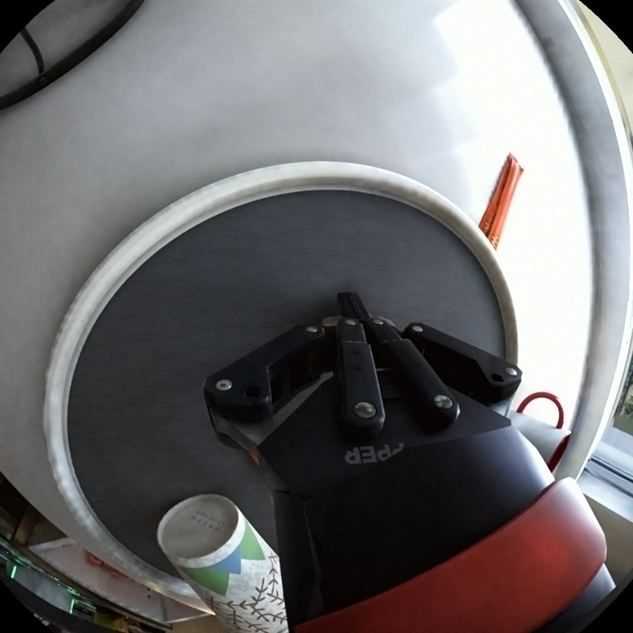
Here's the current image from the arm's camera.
At what distance from the camera does the orange stick packet at (498, 218) appear? (in centimeters) -> 23.9 centimetres
What distance is pixel (359, 512) from the camera at? (in centimeters) -> 3.9 centimetres
Distance of pixel (83, 358) from the lens? (in centimeters) -> 12.1 centimetres
I want the one farther from the camera, pixel (154, 125) or pixel (222, 404). -> pixel (154, 125)
From where the camera is, is pixel (254, 80) the more distant one compared to pixel (133, 254)? -> yes
Can you tell if pixel (395, 156) is more than 30 centimetres away from the camera? -> no
